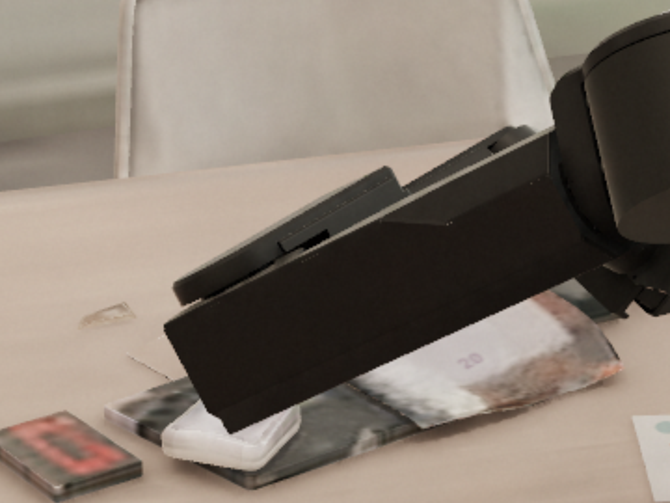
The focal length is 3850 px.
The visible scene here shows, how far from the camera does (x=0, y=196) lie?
11.365 feet

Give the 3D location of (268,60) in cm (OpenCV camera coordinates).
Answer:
(-6.2, -18.0, 362.7)

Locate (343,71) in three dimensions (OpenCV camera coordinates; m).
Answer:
(0.008, -0.170, 3.651)

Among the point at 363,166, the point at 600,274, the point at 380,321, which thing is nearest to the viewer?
the point at 380,321

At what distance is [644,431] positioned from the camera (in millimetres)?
2980

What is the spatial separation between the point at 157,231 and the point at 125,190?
0.344ft

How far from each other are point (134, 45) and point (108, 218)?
0.787ft

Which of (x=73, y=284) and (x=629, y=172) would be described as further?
(x=73, y=284)

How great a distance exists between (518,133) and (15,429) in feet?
1.810

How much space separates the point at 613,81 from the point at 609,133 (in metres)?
0.030

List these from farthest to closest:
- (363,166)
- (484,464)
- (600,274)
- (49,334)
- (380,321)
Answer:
1. (363,166)
2. (49,334)
3. (484,464)
4. (600,274)
5. (380,321)

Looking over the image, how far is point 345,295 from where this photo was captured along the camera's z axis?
2.373 metres

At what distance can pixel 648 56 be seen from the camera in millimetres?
2211

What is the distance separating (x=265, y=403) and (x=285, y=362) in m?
0.045

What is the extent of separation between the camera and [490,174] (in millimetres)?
2303

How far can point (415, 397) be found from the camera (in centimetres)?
300.9

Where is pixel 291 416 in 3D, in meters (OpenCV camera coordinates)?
(-0.033, 0.126, 2.940)

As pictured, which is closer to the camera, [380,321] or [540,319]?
[380,321]

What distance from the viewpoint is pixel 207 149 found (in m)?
3.606

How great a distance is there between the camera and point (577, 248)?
2275mm

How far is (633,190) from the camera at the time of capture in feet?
7.244

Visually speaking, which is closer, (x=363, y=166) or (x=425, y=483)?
(x=425, y=483)

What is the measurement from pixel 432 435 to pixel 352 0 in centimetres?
76.5
